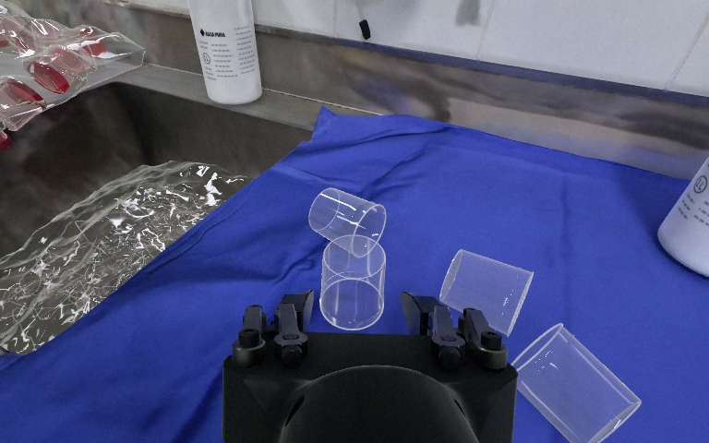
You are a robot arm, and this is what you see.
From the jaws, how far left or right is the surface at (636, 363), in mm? right 196 mm
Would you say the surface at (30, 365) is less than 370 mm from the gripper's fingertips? yep
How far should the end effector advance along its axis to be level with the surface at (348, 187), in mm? 183 mm
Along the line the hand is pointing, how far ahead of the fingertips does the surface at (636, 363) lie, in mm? 14 mm
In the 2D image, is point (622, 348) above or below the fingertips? below
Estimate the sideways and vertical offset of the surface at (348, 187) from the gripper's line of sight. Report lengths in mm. left 4 mm and up 69 mm
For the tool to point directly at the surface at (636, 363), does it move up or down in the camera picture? down
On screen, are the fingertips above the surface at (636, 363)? yep
